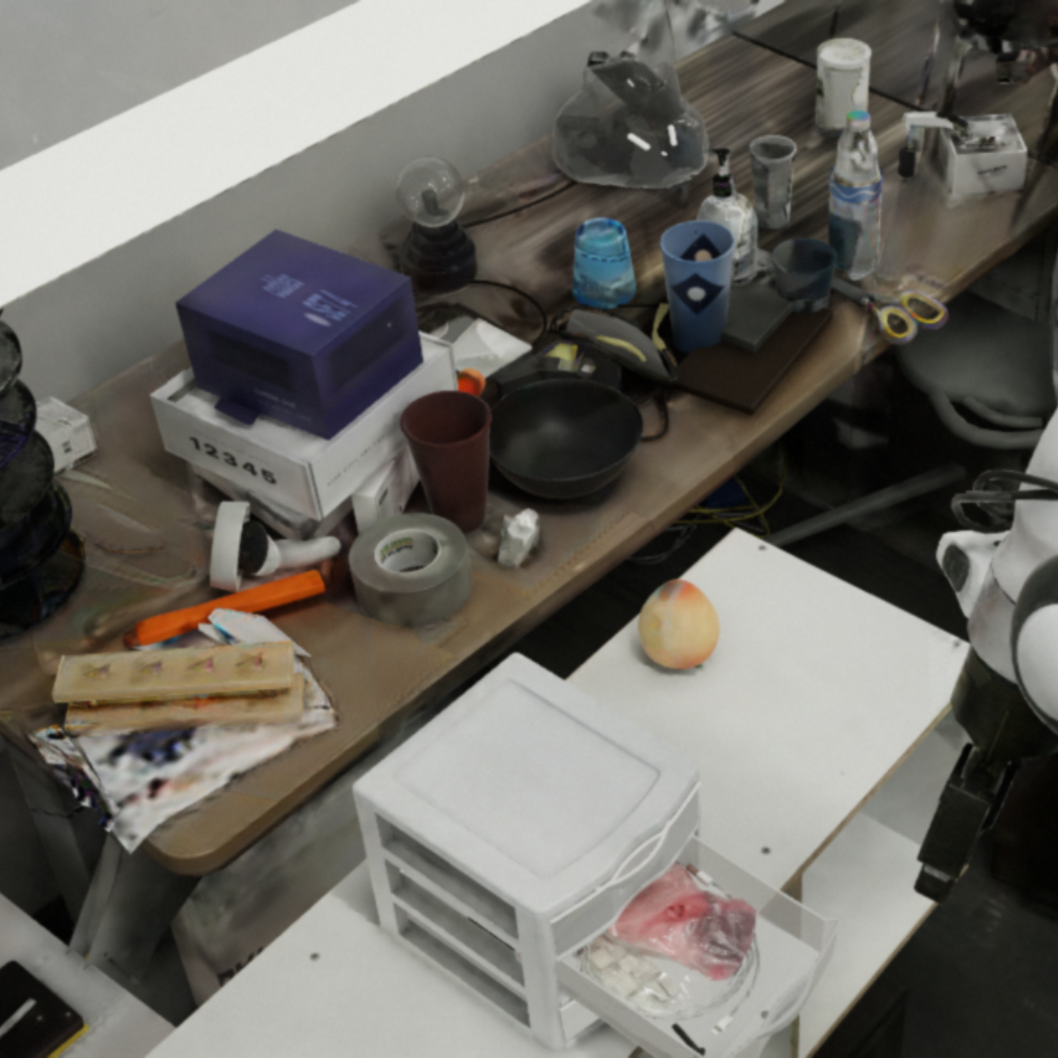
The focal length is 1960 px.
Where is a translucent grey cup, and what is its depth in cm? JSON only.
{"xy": [769, 181], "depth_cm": 241.2}
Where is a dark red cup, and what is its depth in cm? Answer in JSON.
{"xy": [444, 472], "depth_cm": 196.7}
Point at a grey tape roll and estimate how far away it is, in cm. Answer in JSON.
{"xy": [396, 547], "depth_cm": 197.8}
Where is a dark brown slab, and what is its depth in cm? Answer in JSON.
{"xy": [744, 365], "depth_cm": 223.6}
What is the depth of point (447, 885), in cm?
145.7
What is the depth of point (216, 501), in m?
2.077
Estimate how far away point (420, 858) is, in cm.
148.5
